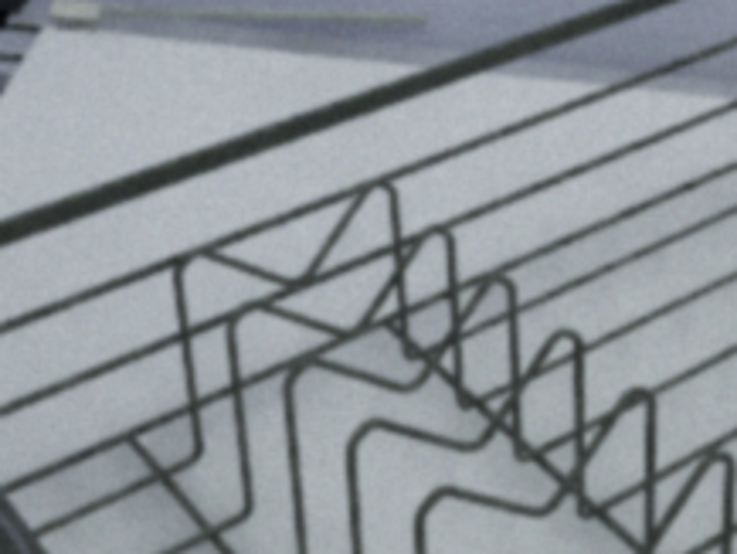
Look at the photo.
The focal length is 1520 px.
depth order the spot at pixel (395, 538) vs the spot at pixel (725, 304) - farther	spot at pixel (725, 304)
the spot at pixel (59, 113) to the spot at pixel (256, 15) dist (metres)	0.131
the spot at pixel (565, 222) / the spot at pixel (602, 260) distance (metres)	0.028
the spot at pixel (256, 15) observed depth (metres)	0.778
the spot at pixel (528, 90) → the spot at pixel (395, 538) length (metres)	0.293
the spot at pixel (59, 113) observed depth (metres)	0.697
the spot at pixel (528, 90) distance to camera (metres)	0.726
